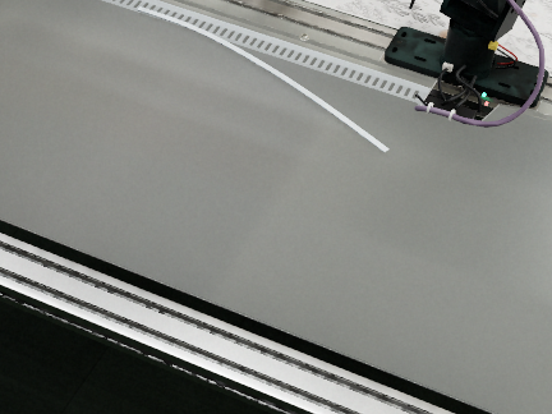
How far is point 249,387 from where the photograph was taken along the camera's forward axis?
3.532 feet

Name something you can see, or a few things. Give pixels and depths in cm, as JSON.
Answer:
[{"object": "white strip", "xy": [274, 70], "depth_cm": 138.6}]

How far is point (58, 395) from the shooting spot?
1.988m

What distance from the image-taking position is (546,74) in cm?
139.4

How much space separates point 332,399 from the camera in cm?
107.1

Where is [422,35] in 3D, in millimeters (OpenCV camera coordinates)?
(188, -221, 1437)

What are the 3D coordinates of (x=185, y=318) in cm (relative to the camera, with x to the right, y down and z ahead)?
(-9.1, 11.3, 113.7)

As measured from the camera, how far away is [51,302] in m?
1.135

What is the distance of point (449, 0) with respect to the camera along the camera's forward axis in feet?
4.430

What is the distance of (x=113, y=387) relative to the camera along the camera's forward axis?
6.574 feet

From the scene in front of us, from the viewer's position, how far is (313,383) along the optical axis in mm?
1082
